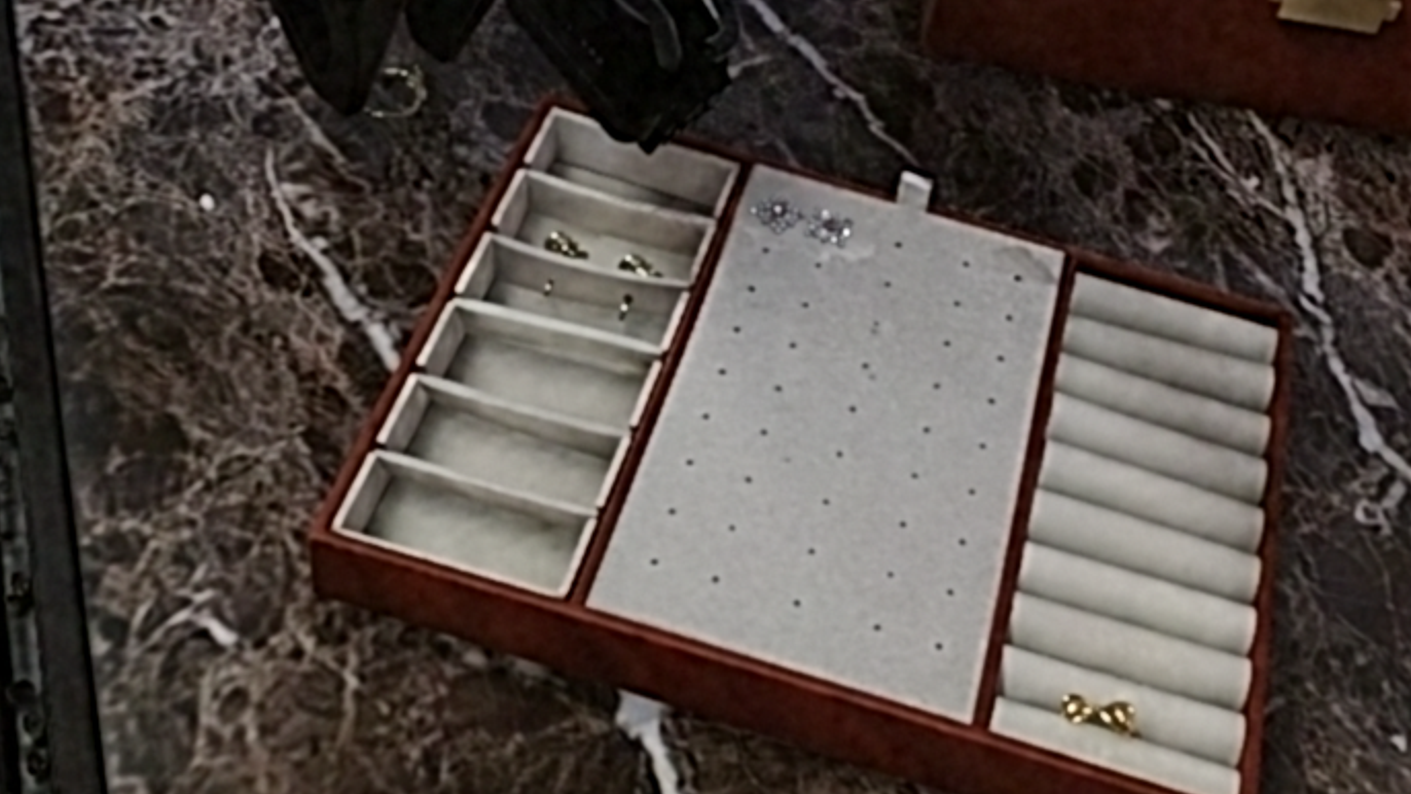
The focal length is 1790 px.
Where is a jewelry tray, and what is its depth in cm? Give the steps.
Pixel: (926, 414)
Endpoints: (420, 322), (1272, 592)
Size in pixels = √((1272 - 420)² + (592 - 322)²) = 894 px
Real size ≈ 21.5 cm
Depth = focal length × real size / size in pixels = 1790 × 21.5 / 894 = 43.0 cm
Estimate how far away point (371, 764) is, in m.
0.382
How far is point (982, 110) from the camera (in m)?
0.555
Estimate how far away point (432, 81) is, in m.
0.526
